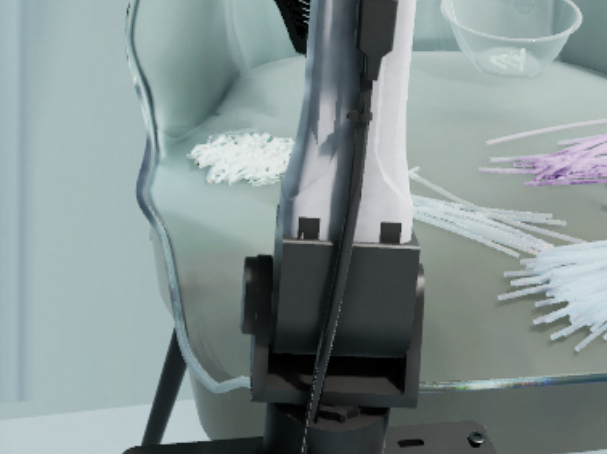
the spot at pixel [339, 158] camera depth (centimetres): 78.3
the clear bowl located at [513, 47] rearward offset from the spot at pixel [399, 283] (centimetres): 43.4
distance camera to the spot at pixel [338, 217] (centimetres): 79.2
the spot at pixel [267, 291] range from camera (centimetres): 81.1
the spot at pixel [399, 283] → the clear bowl located at [513, 47] length (centimetres): 47.6
depth at the spot at pixel [299, 218] (centimetres): 79.1
